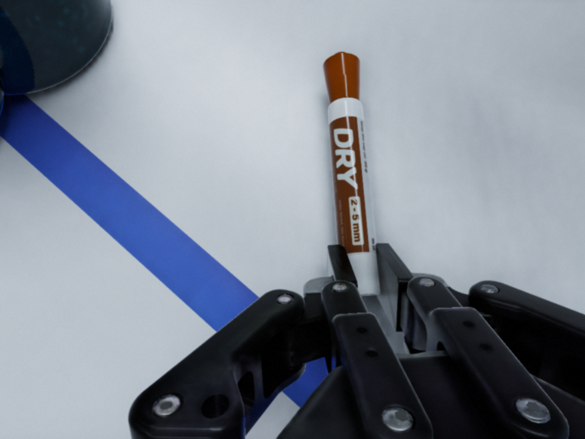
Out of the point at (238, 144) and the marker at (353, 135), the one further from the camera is the point at (238, 144).
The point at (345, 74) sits 7.1 inches from the camera.
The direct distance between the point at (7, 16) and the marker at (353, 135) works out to 6.2 inches.
